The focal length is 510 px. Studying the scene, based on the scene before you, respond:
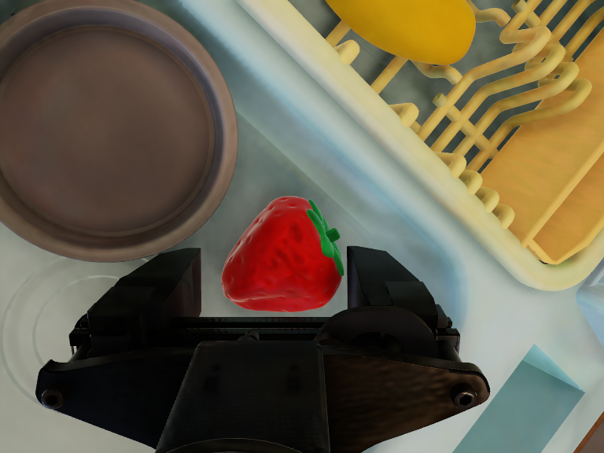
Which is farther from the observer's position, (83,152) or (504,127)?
(504,127)

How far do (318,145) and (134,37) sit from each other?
0.060 metres

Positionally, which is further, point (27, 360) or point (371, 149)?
point (27, 360)

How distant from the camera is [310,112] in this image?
0.465 ft

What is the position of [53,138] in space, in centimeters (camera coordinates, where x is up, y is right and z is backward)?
(2.3, -6.6, -13.5)

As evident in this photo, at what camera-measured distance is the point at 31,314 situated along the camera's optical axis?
0.184 metres

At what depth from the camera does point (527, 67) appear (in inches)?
7.61

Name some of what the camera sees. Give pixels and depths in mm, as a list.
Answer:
- yellow dish rack (554, 197): 160 mm
- red toy (290, 278): 164 mm

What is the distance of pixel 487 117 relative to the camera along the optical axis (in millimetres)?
192

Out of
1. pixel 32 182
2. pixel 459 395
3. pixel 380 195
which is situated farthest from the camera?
pixel 380 195

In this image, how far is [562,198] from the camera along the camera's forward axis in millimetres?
159

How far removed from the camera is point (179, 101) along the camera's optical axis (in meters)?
0.143

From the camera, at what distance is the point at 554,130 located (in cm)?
18.0

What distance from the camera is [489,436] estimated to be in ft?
0.652

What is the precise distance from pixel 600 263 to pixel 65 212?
17.1 cm

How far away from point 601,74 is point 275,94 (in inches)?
4.83

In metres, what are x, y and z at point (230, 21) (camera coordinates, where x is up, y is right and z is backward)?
(0.053, -0.019, -0.132)

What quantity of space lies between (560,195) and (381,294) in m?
0.071
